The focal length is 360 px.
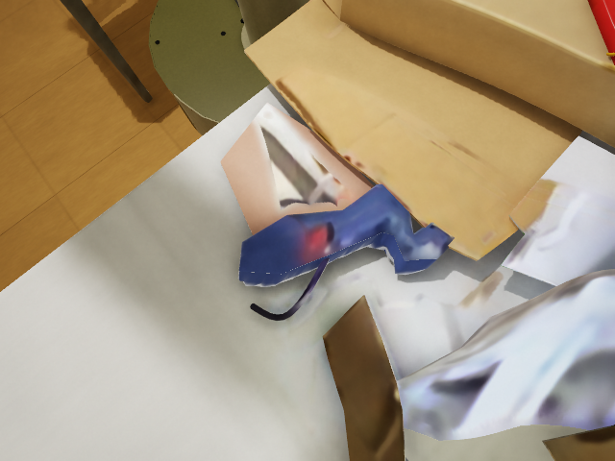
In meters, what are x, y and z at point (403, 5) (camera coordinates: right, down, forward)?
(0.068, -0.159, 0.258)

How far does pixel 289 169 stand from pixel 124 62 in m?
1.071

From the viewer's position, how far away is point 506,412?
16.6 cm

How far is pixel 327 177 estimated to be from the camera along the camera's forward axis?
0.259 metres

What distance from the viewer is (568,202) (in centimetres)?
23.5

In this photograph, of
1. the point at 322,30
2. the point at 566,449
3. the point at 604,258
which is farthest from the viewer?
the point at 322,30

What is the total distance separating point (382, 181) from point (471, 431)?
0.151 metres

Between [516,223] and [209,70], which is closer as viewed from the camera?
[516,223]

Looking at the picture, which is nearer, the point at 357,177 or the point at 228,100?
the point at 357,177

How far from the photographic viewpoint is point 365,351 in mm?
218

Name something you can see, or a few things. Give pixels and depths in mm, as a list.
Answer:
- bent brown cardboard strip (376, 432): 194 mm

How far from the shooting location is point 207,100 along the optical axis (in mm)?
821

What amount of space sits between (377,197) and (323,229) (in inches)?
1.62

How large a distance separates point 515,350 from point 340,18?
0.907ft

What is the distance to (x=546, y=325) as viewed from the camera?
16.6cm

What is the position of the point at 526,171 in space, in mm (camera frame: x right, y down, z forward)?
(153, -41, 256)

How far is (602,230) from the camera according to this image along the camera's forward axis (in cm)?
22.6

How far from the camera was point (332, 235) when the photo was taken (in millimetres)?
233
